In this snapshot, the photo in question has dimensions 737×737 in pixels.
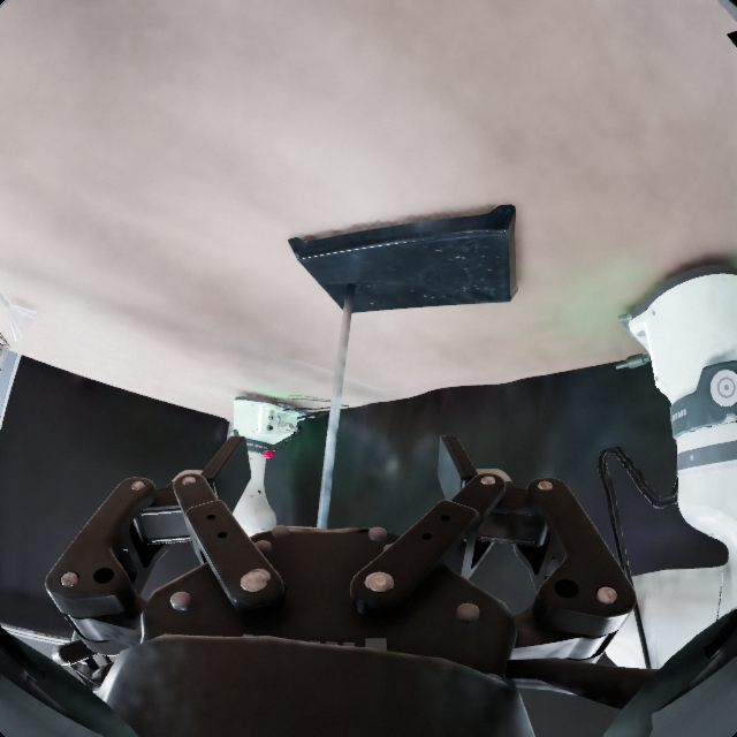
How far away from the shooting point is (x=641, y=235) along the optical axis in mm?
238

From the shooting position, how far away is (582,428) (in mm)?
515

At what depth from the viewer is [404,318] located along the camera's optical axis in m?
0.462

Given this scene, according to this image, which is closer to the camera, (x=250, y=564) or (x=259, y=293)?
(x=250, y=564)

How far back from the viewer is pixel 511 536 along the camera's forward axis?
0.336 feet

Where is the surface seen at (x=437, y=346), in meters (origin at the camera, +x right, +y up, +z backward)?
(0.103, 0.034, -0.531)

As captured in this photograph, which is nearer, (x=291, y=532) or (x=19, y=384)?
(x=291, y=532)

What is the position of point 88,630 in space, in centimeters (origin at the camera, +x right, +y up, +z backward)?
(-7.0, -6.5, -5.1)

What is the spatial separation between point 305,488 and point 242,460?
0.983 m

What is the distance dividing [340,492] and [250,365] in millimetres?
438

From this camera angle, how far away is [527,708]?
381 millimetres

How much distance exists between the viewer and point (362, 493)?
864mm

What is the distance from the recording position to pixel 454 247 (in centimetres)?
28.2

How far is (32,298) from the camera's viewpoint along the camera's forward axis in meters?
0.485

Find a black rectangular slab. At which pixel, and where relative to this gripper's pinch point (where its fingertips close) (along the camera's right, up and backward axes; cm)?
[466,251], offset (9.5, 13.6, -12.0)

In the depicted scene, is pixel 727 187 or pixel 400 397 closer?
pixel 727 187

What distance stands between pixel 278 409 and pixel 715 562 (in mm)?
1044

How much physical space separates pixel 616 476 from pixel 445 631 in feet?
1.817
